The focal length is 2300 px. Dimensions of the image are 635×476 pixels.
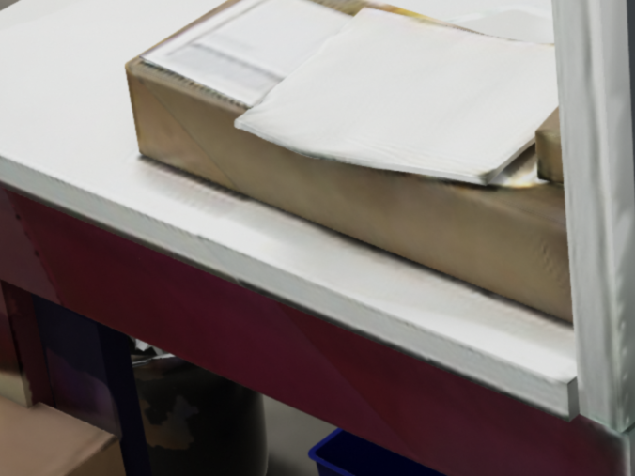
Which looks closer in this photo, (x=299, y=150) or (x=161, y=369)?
(x=299, y=150)

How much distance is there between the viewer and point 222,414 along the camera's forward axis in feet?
8.26

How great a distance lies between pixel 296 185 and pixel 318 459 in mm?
721

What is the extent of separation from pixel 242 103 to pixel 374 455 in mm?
836

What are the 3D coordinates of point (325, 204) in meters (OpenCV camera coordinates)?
(0.006, -0.025, 1.703)

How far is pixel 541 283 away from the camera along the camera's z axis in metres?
1.59

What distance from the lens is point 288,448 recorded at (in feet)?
8.88

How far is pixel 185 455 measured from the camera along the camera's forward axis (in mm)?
2529

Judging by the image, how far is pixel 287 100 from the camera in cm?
168.2

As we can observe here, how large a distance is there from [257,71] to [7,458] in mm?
457

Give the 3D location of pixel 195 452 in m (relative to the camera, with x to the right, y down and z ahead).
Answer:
(-0.134, 0.235, 2.528)

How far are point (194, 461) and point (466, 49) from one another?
3.053 feet

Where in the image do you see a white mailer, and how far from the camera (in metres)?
(494,113), 1.647 metres

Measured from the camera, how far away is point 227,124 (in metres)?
1.73

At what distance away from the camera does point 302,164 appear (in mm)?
1697

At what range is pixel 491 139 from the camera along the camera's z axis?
161.9cm

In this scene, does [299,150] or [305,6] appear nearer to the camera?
[299,150]

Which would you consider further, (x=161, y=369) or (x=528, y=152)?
(x=161, y=369)
